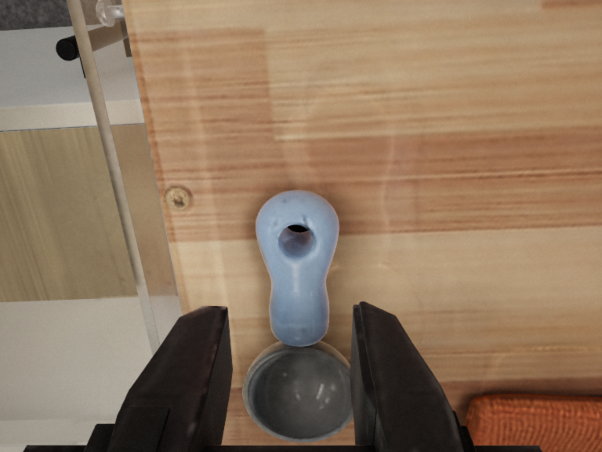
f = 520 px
I'd like the distance from the camera to the point at [382, 435]. Answer in cm. Tell me briefly.
Answer: That's 9.4 centimeters.
Tell which is farther away: the point at [184, 341] or the scoop seen at [314, 392]. Tell me briefly.
Answer: Probably the scoop seen at [314, 392].
Distance of the point at [171, 378] from the lens? Answer in cm. Tell me briefly.
Answer: It's about 10.8 centimeters away.
Give me the range from the camera to the point at [592, 71]. Answer in cm. Tell me briefly.
Answer: 13.4 centimeters from the camera.
From where this photo was taken, how far away is the point at [549, 12]? Answer in cm. Tell me briefly.
Answer: Somewhere near 12.8 centimeters.
